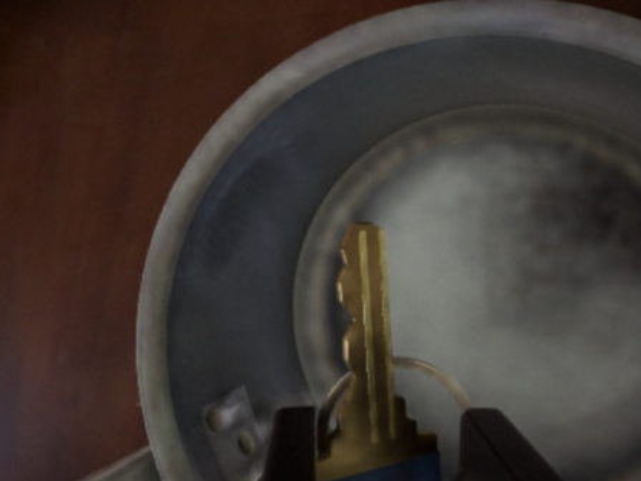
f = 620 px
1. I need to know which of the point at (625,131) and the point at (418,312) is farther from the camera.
point at (418,312)
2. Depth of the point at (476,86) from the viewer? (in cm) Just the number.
16.4
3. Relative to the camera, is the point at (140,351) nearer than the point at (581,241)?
yes
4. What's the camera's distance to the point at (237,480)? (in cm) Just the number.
16.8
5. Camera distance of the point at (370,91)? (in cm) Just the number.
15.4
